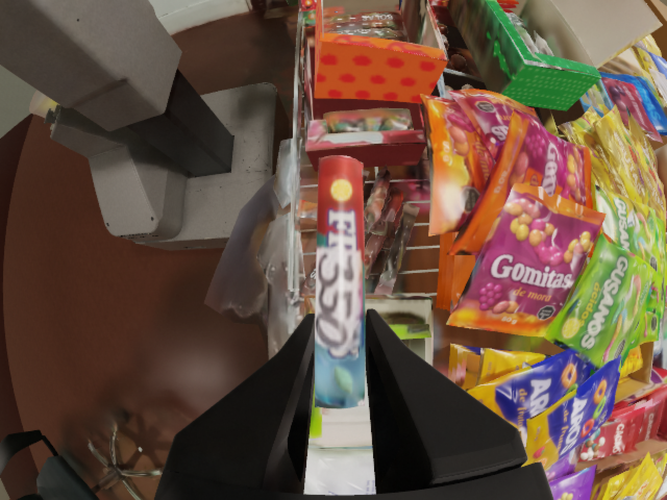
From the camera, how far is the purple gummy bag near <535, 266>? Reply in plain English.
From the lens, the purple gummy bag near <535, 266> is about 7.2 inches away.
Is the blue gummy bag near <594, 409> farther from the camera than the candy roll near <337, 232>, or is it the other way around? Reply in plain English.
Depth comparison of the blue gummy bag near <594, 409> and the candy roll near <337, 232>: the farther is the blue gummy bag.
the depth at the green gummy bag near <601, 307>? Reply in plain English.
The z-distance from the camera to the green gummy bag near <601, 307> is 6.8 inches.
How far does the wrapped sweets near <376, 122> lie from the point of view of this shot? Reply in plain English.
Looking through the camera, the wrapped sweets near <376, 122> are about 11.0 inches away.
So how far away from us is the point at <584, 152> in this picture? Reply in plain English.
The depth of the point at <584, 152> is 7.5 inches.
Tell me the distance from the viewpoint to the point at <456, 284>. Reply in plain English.
The point at <456, 284> lies at roughly 9.6 inches from the camera.
What's the distance from my viewpoint to the point at <488, 25>? Reply in plain English.
The distance between the lens and the point at <488, 25> is 8.1 inches.
Find the depth of the point at <501, 403>. Reply in plain English.
The picture puts the point at <501, 403> at a depth of 7.3 inches.
